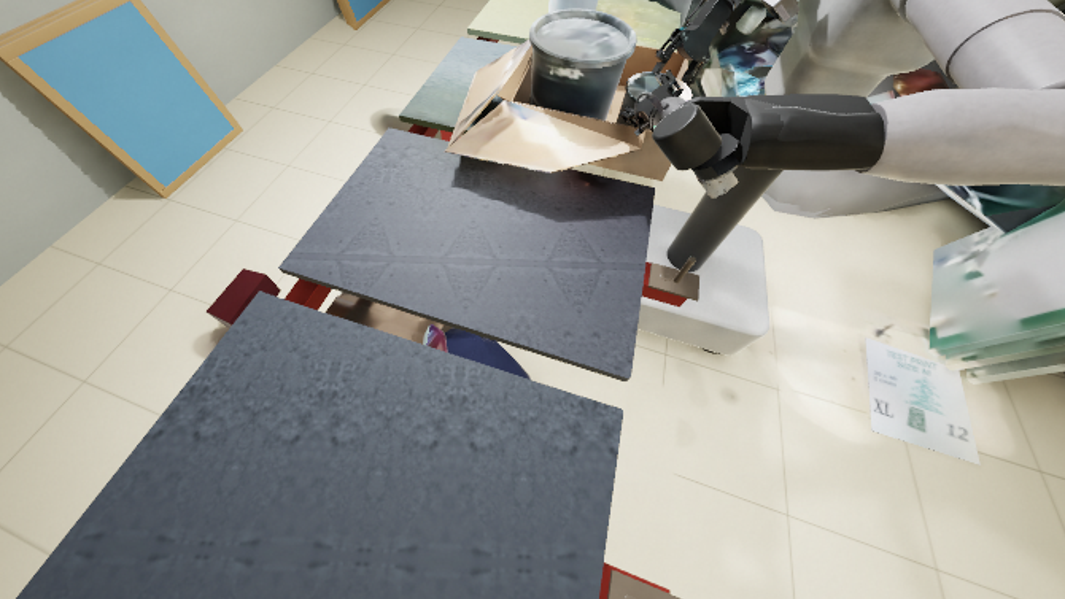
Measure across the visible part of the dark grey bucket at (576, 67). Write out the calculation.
Actual span: about 21.3 cm
Opposite edges: (567, 112), (588, 9)
Span in pixels = sqrt((588 - 567)^2 + (112 - 9)^2) = 105 px
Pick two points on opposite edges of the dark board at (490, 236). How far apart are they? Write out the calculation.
Actual span: about 59.5 cm
Opposite edges: (340, 189), (642, 285)
Span in pixels = sqrt((642 - 340)^2 + (285 - 189)^2) = 317 px
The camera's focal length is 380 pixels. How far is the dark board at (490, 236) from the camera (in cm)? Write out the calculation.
Depth = focal length * actual span / span in pixels = 380 * 59.5 / 317 = 71.3 cm
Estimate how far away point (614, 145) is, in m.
0.697
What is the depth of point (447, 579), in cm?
42.6
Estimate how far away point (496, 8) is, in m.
1.216
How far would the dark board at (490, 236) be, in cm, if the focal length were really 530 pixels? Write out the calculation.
Depth = focal length * actual span / span in pixels = 530 * 59.5 / 317 = 99.5 cm
